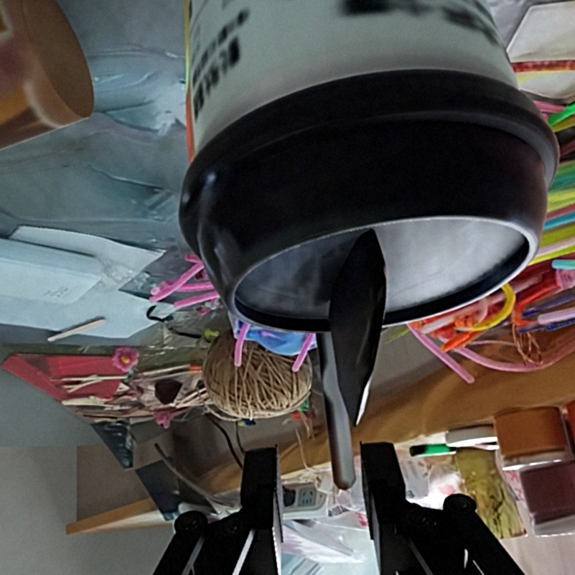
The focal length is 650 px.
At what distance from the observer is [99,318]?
69.6 cm

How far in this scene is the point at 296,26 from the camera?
12.9cm

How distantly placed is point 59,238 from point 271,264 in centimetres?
41.5

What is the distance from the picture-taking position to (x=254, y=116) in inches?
4.88

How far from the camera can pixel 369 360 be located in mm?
143

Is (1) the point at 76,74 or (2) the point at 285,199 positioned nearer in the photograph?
(2) the point at 285,199

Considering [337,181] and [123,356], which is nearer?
[337,181]

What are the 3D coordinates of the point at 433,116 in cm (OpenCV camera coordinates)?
(2.6, -3.1, 11.8)

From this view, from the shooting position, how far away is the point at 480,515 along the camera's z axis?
813 millimetres

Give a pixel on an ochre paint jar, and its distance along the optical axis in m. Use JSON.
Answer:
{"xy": [523, 429], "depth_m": 0.610}

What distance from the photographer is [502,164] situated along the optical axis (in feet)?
0.40

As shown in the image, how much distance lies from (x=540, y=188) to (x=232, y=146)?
6.3 centimetres

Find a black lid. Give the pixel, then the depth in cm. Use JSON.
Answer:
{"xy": [340, 210], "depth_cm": 11.8}

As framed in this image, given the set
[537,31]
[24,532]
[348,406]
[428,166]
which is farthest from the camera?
[24,532]

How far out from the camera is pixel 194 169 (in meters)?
0.14

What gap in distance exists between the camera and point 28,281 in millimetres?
537

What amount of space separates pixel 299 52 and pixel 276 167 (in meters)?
0.02

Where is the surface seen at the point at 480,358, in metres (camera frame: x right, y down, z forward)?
(0.171, 0.063, 0.578)

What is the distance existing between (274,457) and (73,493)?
1.99 meters
